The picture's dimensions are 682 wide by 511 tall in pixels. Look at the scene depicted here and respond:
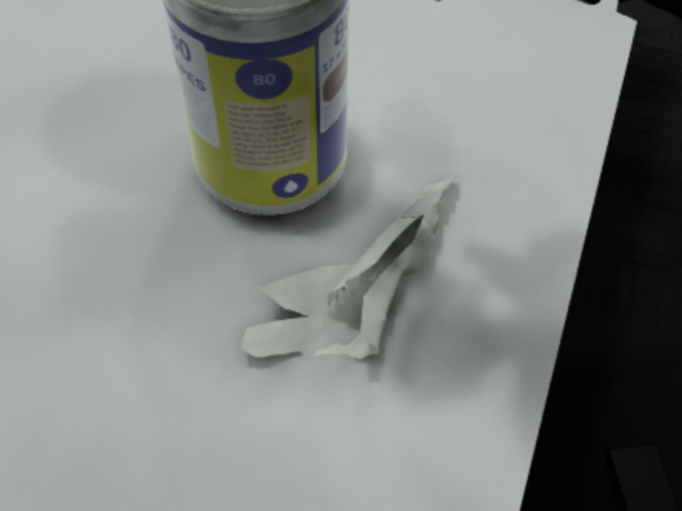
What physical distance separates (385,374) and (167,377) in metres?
0.134

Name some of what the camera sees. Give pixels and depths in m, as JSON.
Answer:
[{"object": "wipes bottle", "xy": [279, 90], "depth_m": 0.522}, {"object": "white tissue", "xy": [397, 248], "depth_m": 0.608}]

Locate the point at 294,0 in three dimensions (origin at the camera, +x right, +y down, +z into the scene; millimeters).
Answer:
(-24, -135, 473)

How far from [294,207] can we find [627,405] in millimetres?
890

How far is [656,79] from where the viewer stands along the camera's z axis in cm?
171.0

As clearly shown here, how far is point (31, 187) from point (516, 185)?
34.3 cm

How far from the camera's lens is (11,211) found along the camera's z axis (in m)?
0.627

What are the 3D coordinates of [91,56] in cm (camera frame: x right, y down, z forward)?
(-19.6, -15.7, 71.0)

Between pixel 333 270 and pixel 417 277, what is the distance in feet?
0.185

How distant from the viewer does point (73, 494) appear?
1.707 feet

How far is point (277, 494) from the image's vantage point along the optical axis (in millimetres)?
521

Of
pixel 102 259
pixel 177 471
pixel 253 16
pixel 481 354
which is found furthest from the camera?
pixel 102 259

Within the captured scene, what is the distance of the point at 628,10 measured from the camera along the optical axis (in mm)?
391

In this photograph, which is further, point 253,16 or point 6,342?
point 6,342

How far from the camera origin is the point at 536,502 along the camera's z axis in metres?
1.261

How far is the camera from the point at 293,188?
60.3 centimetres

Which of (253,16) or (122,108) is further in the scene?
(122,108)

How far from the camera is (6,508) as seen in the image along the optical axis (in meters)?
0.516
